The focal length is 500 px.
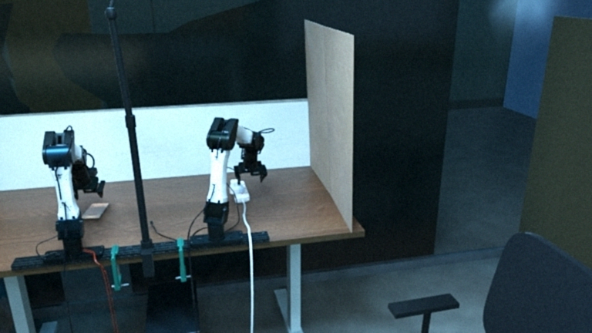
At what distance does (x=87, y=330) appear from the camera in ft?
8.614

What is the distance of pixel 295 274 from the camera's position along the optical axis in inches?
96.28

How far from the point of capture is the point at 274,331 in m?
2.608

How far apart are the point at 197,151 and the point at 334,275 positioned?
114.5 centimetres

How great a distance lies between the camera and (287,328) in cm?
258.4

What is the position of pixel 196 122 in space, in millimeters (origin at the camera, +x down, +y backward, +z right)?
(-219, -2533, -498)

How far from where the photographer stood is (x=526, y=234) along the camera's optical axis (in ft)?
5.676

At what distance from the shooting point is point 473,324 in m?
2.660

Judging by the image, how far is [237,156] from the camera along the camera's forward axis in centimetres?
263.6

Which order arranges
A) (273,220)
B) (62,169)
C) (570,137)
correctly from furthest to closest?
(570,137)
(273,220)
(62,169)

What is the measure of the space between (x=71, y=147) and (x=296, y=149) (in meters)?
1.262

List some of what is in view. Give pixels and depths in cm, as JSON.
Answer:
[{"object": "thin rectangular slab", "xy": [100, 208], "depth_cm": 220.8}]

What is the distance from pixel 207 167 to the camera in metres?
2.622

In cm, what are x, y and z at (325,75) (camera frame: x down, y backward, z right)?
(-39.2, -216.4, 12.7)

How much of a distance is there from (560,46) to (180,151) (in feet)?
7.028

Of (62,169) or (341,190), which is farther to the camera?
(341,190)

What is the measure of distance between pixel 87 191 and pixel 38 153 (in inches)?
21.92

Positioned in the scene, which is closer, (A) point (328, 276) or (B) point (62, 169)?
(B) point (62, 169)
